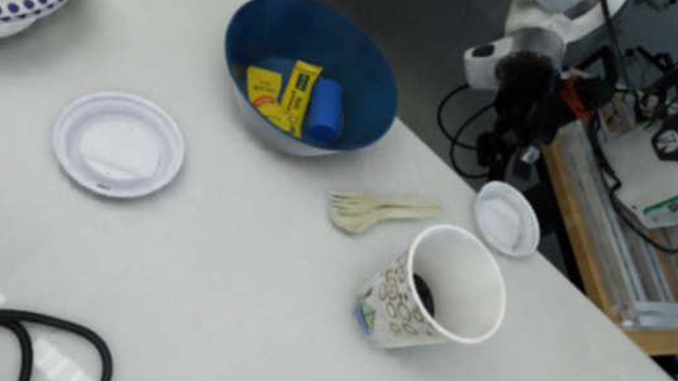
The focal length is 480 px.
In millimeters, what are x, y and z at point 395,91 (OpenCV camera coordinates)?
(57, -100, 488)

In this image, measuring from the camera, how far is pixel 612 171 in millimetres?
807

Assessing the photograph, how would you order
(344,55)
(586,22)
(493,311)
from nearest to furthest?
(493,311) < (344,55) < (586,22)

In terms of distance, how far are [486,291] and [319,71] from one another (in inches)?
11.47

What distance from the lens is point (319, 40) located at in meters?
0.52

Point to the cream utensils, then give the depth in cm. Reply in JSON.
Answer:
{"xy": [343, 221], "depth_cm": 46.7}

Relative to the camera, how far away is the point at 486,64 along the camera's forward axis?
2.229 ft

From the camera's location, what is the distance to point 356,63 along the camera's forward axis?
51.8cm

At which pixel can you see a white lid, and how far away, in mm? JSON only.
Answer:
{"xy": [501, 213], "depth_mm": 577}

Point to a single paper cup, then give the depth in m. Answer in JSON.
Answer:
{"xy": [468, 264], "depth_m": 0.395}

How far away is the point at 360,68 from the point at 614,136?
1.969ft

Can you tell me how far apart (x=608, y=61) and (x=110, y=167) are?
1.00 metres

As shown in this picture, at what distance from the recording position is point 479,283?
389 mm

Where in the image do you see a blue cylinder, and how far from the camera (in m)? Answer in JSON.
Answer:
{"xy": [323, 100], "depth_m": 0.489}

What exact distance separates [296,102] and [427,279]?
22.0 cm

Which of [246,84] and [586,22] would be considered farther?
[586,22]

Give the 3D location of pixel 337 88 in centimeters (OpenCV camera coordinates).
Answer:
(-0.2, -10.5, 50.2)

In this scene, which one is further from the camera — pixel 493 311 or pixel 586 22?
pixel 586 22

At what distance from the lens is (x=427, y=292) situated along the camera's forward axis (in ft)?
1.37

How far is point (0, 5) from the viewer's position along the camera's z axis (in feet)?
1.12

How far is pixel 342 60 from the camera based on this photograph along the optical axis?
0.52 m

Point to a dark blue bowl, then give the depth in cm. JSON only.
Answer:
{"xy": [298, 22], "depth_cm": 50.0}

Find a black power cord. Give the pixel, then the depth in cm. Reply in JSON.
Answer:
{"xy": [26, 370], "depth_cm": 30.5}
